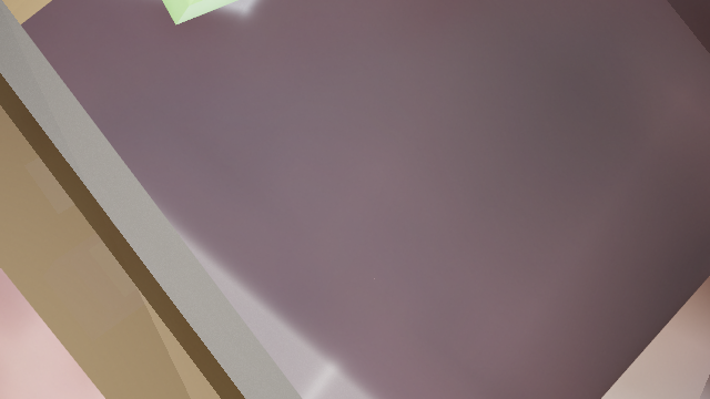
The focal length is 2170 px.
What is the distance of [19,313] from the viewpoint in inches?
16.52

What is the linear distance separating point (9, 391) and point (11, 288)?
0.021 metres

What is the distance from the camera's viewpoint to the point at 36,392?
0.415 m

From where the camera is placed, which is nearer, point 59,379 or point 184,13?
point 59,379

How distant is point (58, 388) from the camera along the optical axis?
0.417 m

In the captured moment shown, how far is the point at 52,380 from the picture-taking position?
417 millimetres

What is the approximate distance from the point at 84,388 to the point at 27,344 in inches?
0.55

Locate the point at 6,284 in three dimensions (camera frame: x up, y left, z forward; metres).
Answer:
(-0.016, 0.068, 0.421)

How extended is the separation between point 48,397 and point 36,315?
1.7cm

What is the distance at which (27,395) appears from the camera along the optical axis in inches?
16.32

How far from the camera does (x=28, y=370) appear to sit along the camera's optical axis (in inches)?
16.39

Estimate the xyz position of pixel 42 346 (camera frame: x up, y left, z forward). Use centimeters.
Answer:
(-2.8, 6.0, 41.9)

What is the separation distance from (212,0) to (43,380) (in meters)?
0.087

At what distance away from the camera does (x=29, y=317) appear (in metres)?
0.420

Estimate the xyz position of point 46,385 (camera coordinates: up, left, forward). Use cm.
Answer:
(-3.6, 5.9, 41.7)

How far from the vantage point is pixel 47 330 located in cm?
42.0

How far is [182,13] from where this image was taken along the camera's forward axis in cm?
44.6

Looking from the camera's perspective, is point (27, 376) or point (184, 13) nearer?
point (27, 376)

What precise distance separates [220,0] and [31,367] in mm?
88

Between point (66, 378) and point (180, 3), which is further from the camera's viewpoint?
point (180, 3)
